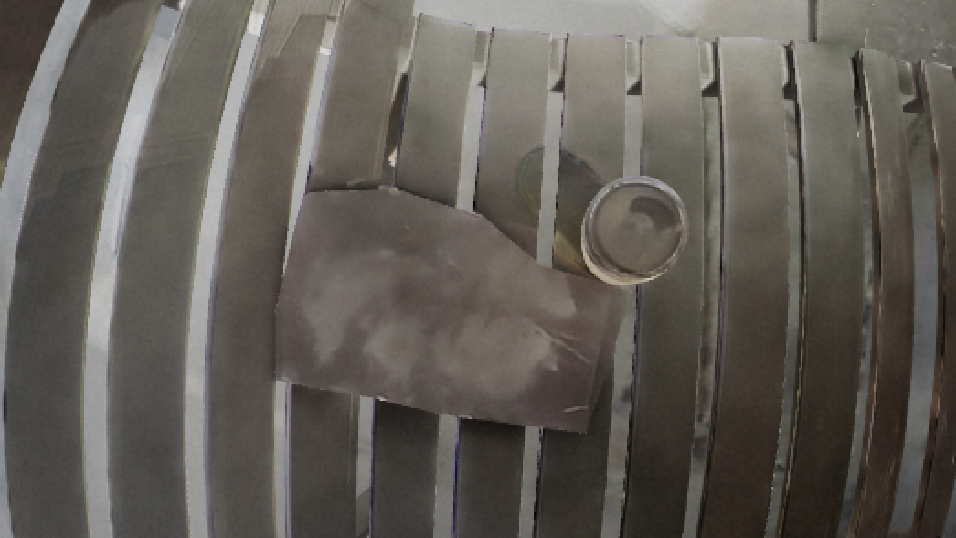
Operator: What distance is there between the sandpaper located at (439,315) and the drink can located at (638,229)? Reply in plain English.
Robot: I'd say 152 millimeters.
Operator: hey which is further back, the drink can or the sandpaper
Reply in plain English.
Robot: Farther: the sandpaper
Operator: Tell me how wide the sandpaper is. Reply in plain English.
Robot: Somewhere near 140 millimeters.
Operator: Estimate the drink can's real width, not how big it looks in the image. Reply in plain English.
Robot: Something like 56 millimeters.
